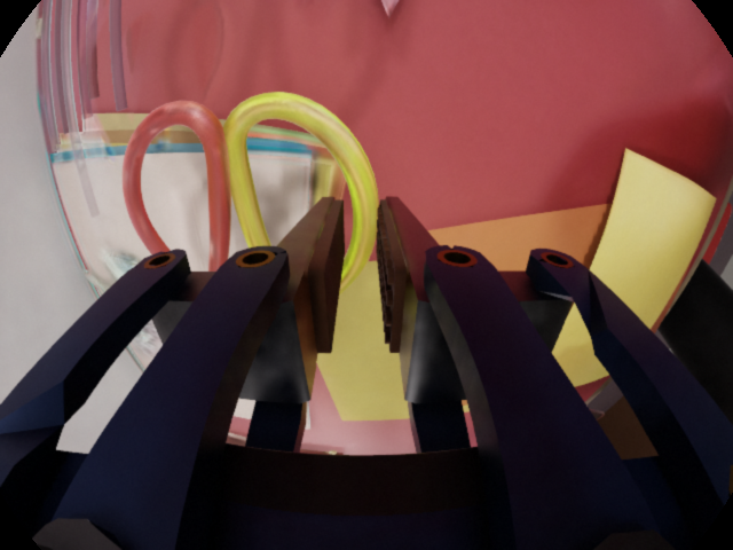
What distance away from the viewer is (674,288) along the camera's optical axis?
168 millimetres

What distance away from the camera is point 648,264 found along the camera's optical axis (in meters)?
0.152

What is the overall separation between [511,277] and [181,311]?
0.054 meters

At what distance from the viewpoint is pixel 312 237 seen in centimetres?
6.1

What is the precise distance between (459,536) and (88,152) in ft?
0.752

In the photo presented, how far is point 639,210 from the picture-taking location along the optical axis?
0.427 ft

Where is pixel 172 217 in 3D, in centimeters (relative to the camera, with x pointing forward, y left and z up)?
(14.4, 11.4, 3.4)

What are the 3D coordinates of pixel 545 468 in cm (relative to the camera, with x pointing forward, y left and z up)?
(1.3, -1.1, -1.2)

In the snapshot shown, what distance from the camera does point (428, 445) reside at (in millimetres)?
42

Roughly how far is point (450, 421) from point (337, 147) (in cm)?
7.5

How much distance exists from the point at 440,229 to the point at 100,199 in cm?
21.9

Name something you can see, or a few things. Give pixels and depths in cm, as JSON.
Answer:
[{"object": "yellow paper sheet", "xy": [629, 256], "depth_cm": 14.9}]

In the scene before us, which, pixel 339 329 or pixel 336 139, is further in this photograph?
pixel 339 329

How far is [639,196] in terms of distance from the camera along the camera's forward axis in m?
0.126

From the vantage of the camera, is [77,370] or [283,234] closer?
[77,370]

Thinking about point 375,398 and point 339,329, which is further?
point 375,398

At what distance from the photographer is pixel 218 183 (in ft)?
0.282

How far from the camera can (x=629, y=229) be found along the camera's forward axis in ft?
0.453
